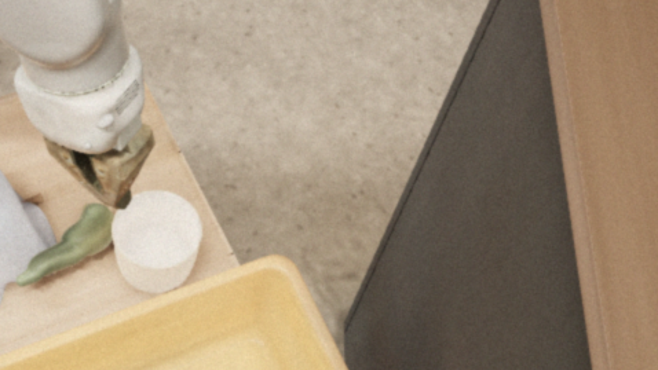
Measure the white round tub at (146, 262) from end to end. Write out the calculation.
Actual size ≈ 11.3 cm
Opposite edges: (156, 189), (156, 292)
Apparent size = 292 − 189 = 103 px
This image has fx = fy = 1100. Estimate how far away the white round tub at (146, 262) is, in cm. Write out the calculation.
Depth = focal length × actual size / apparent size = 1100 × 11.3 / 103 = 120.7 cm
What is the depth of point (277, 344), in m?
1.177
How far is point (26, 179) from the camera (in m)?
1.261
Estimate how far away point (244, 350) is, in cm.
119.3
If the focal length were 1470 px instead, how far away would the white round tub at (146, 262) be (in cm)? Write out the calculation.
Depth = focal length × actual size / apparent size = 1470 × 11.3 / 103 = 161.3 cm
